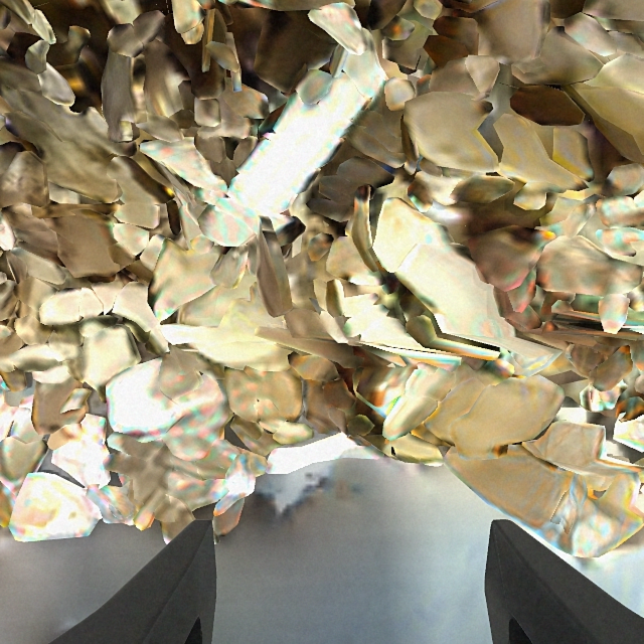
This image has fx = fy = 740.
The distance of pixel x=640, y=556 from the single dried slice located at x=81, y=457 is about 180 millimetres.
The z-distance from the camera to the single dried slice located at x=81, y=457 is 245 millimetres.
In this image, the depth of pixel x=462, y=127 is roughly 164 millimetres.
The depth of pixel x=28, y=407 is 256 millimetres.
The distance between the lens and pixel x=121, y=84 is 180 millimetres.
Along the camera's viewing axis, pixel x=96, y=547 is 251 millimetres out.
As the crow flies, pixel x=121, y=84 to pixel x=462, y=127 is 83 millimetres.
The camera's distance to pixel x=41, y=368 comes out to 245 millimetres.
